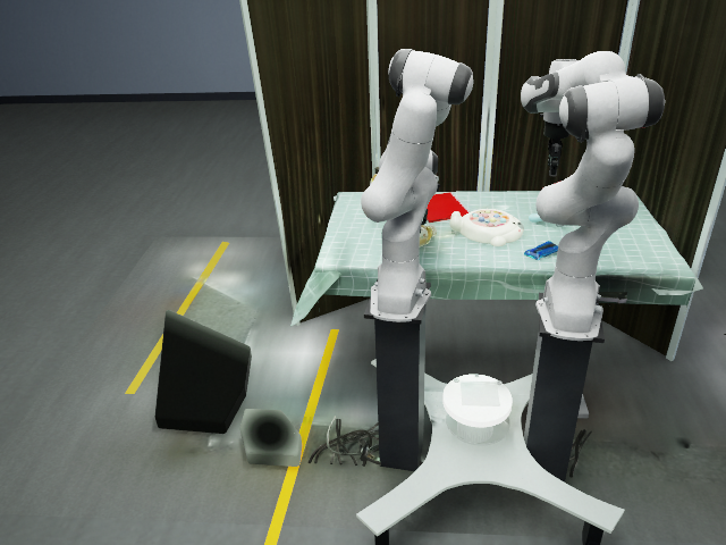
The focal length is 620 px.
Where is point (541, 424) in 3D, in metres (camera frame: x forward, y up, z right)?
(1.986, -0.484, 0.571)

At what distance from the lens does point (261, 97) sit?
238.7 centimetres

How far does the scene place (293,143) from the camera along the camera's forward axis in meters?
2.56

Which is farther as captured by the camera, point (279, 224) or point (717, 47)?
point (279, 224)

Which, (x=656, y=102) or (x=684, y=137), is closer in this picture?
(x=656, y=102)

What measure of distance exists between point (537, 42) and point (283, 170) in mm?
1159

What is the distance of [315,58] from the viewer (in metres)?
2.45

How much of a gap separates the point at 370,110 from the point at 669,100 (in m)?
1.18

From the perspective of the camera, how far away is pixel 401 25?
2.52 meters

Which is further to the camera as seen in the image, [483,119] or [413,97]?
[483,119]

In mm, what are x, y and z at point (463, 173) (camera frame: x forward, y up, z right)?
(2877, 460, 465)

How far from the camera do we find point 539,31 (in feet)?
8.17

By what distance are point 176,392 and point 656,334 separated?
2068 mm

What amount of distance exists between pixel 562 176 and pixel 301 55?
1245 mm

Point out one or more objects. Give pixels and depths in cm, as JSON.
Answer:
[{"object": "black container", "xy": [187, 391], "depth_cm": 254.5}]

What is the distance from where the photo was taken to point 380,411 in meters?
2.12

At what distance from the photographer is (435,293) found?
2085 mm

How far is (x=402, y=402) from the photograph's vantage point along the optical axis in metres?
2.07
